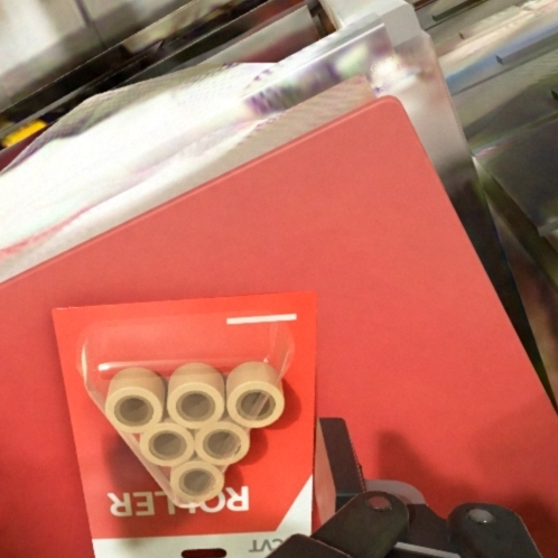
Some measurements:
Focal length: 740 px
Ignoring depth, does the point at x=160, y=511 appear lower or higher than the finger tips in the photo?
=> Lower.
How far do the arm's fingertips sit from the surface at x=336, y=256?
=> About 7.1 cm.
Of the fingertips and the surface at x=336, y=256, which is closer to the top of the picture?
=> The surface at x=336, y=256.
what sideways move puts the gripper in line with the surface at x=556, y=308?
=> Right by 14.4 cm.
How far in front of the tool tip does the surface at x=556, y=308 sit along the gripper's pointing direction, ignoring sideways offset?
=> About 8.8 cm.
